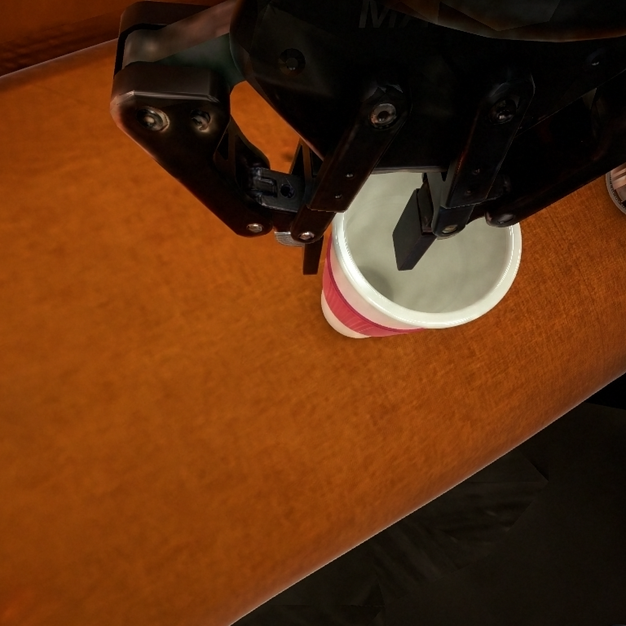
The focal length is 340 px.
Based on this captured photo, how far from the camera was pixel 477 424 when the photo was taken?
33.0 centimetres

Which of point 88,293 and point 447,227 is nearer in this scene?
point 447,227

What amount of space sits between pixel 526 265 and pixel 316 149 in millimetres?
329

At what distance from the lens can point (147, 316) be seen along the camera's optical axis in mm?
285

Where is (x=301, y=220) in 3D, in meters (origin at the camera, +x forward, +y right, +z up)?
(0.111, -0.004, 0.031)

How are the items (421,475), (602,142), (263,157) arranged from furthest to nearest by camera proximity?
(421,475) → (263,157) → (602,142)

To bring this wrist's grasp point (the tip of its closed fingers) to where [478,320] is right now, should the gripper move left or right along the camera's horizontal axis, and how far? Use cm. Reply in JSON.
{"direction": "right", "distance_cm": 13.8}

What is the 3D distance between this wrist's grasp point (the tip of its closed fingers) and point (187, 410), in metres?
0.20

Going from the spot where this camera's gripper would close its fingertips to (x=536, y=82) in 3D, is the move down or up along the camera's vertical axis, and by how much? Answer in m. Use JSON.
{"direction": "up", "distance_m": 0.019}

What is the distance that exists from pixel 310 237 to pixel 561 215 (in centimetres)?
35.2

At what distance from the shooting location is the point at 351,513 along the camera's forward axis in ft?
1.01

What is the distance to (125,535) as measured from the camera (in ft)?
0.86

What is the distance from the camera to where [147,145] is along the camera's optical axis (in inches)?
3.00

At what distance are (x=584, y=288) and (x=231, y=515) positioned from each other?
404 mm

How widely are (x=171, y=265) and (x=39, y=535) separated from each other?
229 mm

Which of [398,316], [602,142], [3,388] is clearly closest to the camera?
[602,142]

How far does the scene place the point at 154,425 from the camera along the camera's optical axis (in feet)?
0.90

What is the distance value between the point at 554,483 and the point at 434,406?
74.3 cm

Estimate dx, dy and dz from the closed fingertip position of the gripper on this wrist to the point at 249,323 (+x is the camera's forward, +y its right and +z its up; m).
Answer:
(0.124, -0.078, -0.039)

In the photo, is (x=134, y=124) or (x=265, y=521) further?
(x=265, y=521)

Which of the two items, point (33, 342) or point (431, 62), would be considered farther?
point (33, 342)

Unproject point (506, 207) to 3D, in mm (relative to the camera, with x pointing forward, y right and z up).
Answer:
(114, 66, 36)

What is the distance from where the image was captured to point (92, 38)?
1.046 ft

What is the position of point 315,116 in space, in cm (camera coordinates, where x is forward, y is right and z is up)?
(7.6, 0.1, 4.5)

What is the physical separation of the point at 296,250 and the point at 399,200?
128 mm

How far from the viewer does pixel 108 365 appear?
27.6cm

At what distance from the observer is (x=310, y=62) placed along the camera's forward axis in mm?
64
